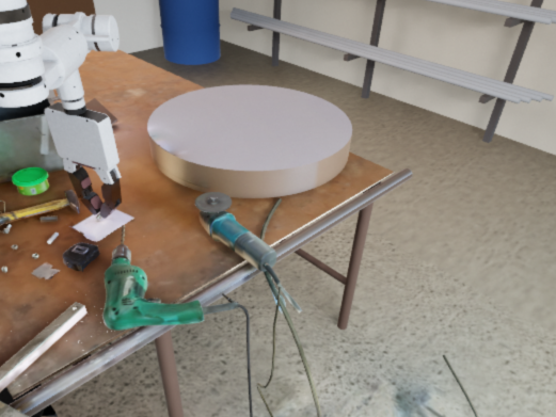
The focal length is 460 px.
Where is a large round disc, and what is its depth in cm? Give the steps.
Position in the image: (308, 155)
Edges: (149, 141), (351, 141)
Size in pixels = 351 - 149 = 202 px
True size ≈ 63.4 cm
Distance = focal length * true size / size in pixels = 460 * 63.4 / 202 = 144.4 cm
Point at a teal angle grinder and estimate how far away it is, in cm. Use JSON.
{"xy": [225, 221], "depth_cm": 113.5}
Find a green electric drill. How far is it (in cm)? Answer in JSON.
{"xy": [142, 311], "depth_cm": 91.7}
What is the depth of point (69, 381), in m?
0.848
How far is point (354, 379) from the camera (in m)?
1.724
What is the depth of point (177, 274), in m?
1.079
